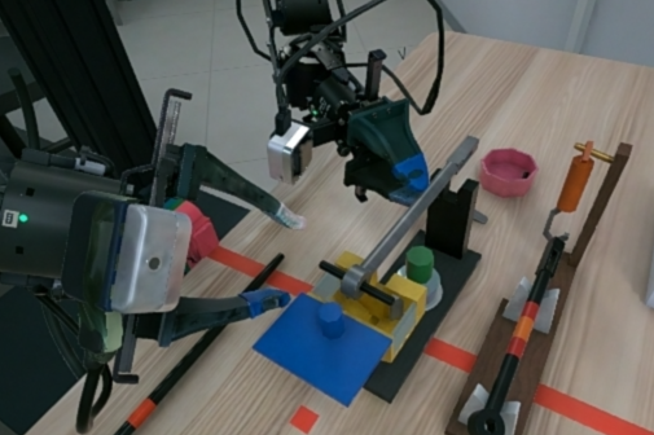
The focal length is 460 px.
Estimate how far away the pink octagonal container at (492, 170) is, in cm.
57.1
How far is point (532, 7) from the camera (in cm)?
172.3
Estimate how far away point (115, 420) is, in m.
0.403
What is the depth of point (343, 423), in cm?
39.4
